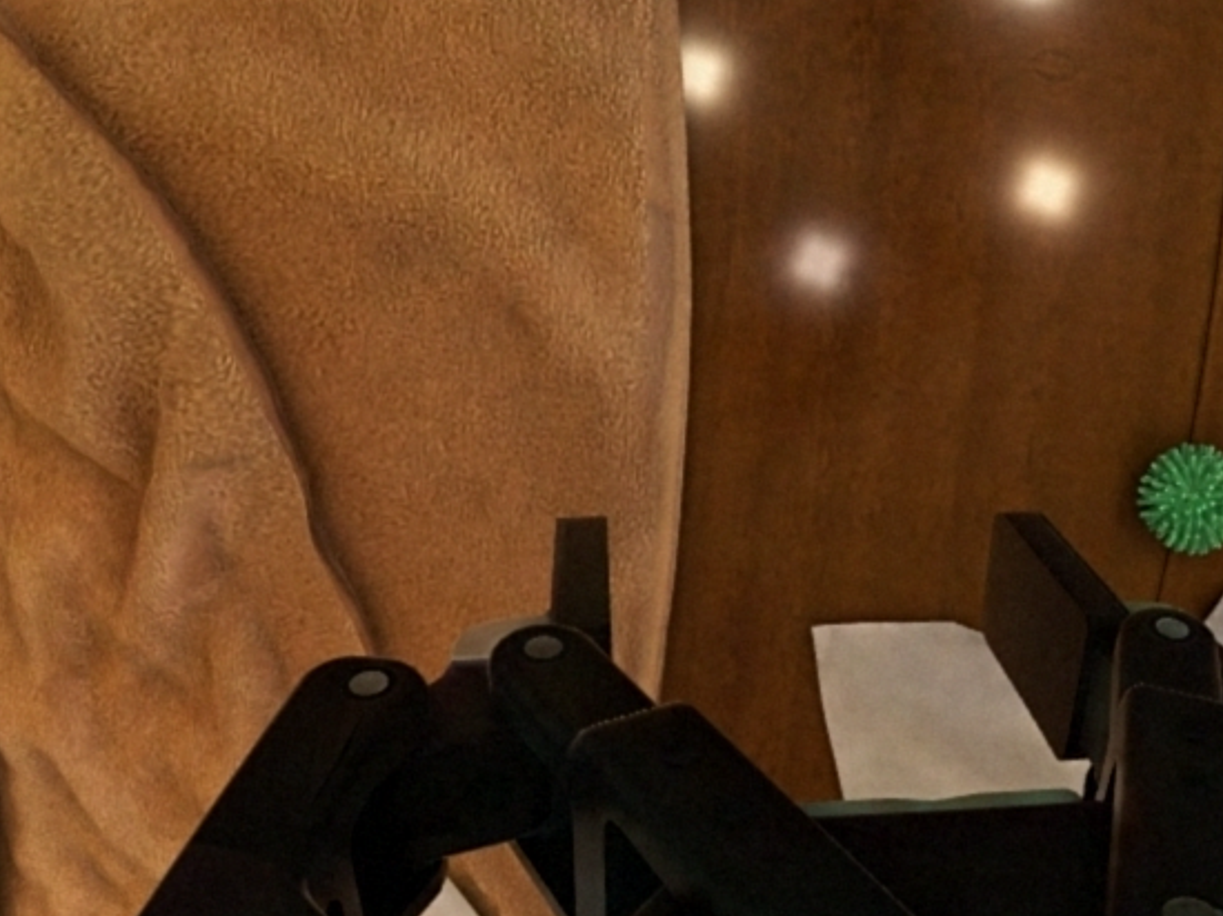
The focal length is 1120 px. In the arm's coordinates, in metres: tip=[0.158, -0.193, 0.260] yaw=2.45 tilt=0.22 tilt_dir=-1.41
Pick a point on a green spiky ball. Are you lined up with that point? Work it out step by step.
Green spiky ball: at (1206, 512)
Where the gripper would land: (788, 371)
Gap right in the image: about 0.148 m
Gap up in the image: about -0.037 m
Image right, in the arm's axes = (cos(yaw), sin(yaw)) = (cos(2.45), sin(2.45)) = (-0.770, 0.638)
Image up, in the arm's axes = (-sin(yaw), cos(yaw)) = (-0.638, -0.770)
Move = gap right * image right + gap up * image up = 0.148 * (-0.770, 0.638) + (-0.037) * (-0.638, -0.770) = (-0.090, 0.123) m
Goal = tip + move = (0.158, -0.193) + (-0.090, 0.123) = (0.068, -0.070) m
Distance to move = sqrt((-0.090)^2 + 0.123^2) = 0.152 m
Lined up (within 0.02 m)? 0.152 >= 0.02, so no
